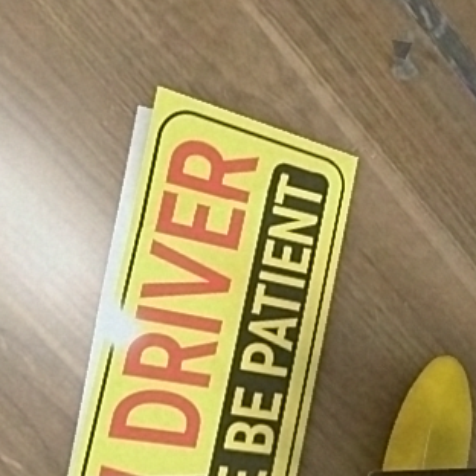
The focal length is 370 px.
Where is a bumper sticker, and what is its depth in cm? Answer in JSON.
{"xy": [263, 272], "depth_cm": 18.1}
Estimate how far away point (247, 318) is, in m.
0.179
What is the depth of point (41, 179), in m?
0.166
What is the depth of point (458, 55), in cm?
20.9
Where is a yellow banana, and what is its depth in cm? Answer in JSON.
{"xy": [427, 403], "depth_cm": 17.3}
